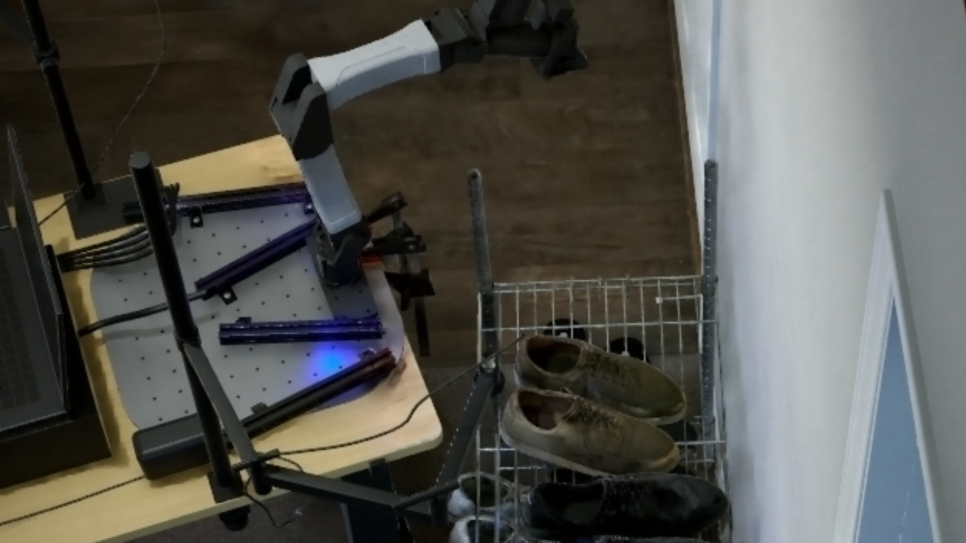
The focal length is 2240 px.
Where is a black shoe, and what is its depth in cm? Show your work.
Pixel: (598, 508)
Edges: (521, 508), (729, 503)
Size in pixels = sqrt((729 - 521)^2 + (508 - 503)^2) = 208 px
Real size: about 32.2 cm
Distance = focal length * real size / size in pixels = 2240 * 32.2 / 208 = 346.8 cm
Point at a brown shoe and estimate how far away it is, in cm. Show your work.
Pixel: (610, 440)
Edges: (506, 407), (676, 464)
Size in pixels = sqrt((676 - 506)^2 + (464 - 407)^2) = 179 px
Real size: about 28.4 cm
Distance = focal length * real size / size in pixels = 2240 * 28.4 / 179 = 355.4 cm
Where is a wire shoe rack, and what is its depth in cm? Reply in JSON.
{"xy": [706, 409], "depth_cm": 409.9}
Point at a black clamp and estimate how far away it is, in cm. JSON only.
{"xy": [414, 245], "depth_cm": 355.8}
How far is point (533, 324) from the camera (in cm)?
448.2
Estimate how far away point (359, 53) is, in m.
3.195
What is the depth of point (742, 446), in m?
3.734
